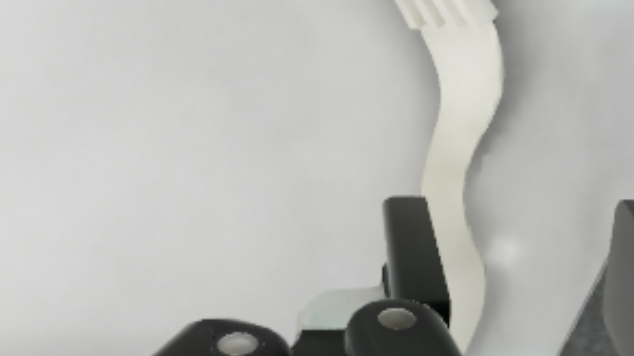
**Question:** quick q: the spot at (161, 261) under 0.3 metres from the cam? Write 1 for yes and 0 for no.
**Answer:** 1

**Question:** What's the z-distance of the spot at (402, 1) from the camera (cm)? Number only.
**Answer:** 18.8

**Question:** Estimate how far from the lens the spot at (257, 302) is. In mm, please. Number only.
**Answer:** 211

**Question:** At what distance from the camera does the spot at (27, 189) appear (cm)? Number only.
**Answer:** 19.6

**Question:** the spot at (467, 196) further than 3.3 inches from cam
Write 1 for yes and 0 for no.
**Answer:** 1

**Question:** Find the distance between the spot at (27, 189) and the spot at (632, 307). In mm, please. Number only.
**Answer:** 107

